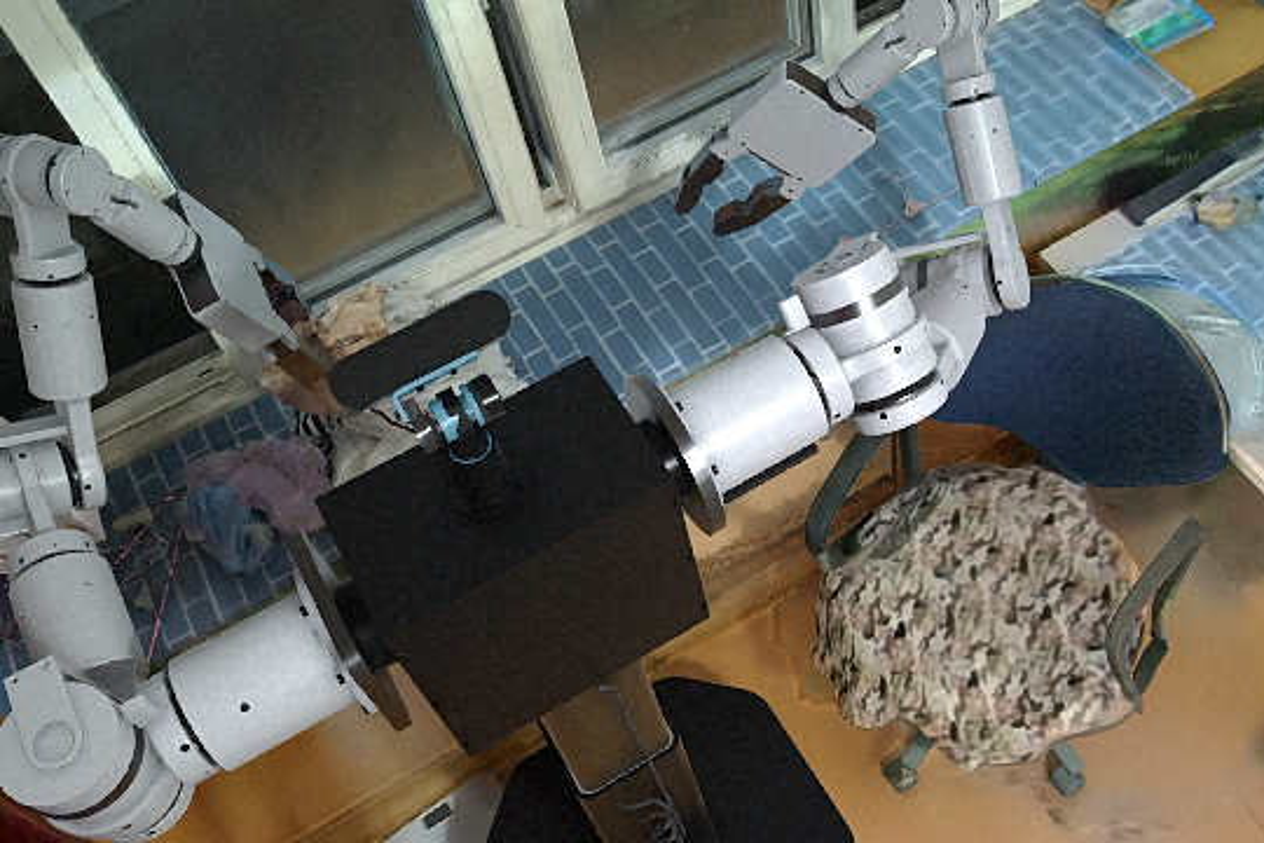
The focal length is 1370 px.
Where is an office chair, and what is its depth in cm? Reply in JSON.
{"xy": [1019, 584], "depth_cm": 222.5}
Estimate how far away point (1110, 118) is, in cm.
216.4
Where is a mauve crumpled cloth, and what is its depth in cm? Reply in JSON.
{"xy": [272, 485], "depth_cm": 190.7}
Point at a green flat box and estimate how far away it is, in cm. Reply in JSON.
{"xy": [1192, 19], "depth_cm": 224.0}
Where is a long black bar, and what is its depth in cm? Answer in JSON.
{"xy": [1218, 167], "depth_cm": 230.5}
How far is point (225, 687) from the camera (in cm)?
118.6
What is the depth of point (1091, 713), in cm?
208.4
